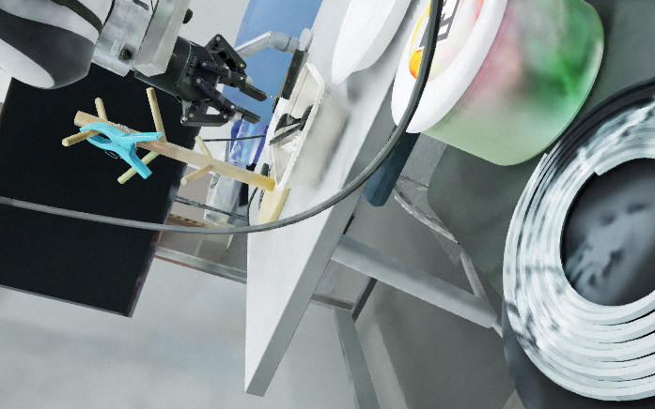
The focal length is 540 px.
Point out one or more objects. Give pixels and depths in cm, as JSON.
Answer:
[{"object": "blue clip", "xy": [128, 142], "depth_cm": 84.2}, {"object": "white plate", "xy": [363, 22], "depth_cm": 75.0}, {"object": "wooden mug tree", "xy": [274, 206], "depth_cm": 88.3}]

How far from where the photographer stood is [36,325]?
143.5 centimetres

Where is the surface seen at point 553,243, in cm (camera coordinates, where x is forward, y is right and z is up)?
(19.7, 8.4, -1.5)

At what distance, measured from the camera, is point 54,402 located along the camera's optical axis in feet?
4.082

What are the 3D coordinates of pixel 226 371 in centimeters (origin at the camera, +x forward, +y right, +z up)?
(157.1, -29.5, -49.2)

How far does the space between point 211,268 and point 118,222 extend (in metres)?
1.725

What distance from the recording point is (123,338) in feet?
4.997

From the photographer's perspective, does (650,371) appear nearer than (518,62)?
Yes

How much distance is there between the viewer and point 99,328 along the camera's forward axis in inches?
59.73

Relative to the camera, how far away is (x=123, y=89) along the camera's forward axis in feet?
3.691

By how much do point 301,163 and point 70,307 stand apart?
46.06 inches

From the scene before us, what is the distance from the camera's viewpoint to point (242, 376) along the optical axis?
1581 mm

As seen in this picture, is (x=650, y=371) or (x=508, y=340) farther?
(x=508, y=340)

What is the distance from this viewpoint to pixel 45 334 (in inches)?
55.86

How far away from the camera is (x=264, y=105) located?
5.729ft

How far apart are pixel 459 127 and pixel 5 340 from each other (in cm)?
143.2

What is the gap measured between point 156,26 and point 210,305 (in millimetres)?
1342

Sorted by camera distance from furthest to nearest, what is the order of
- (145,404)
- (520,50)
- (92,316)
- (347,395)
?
(347,395), (92,316), (145,404), (520,50)
